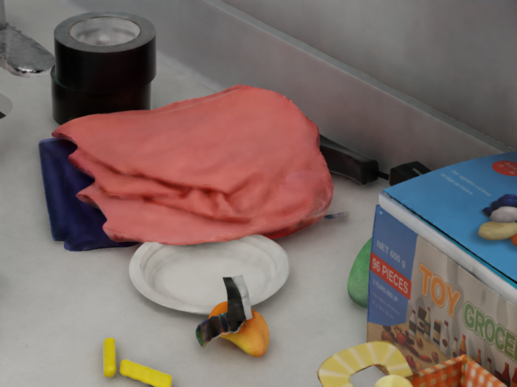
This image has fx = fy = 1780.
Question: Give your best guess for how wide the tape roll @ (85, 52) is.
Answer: approximately 0.4 feet

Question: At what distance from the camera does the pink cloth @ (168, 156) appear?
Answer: approximately 6.0 feet

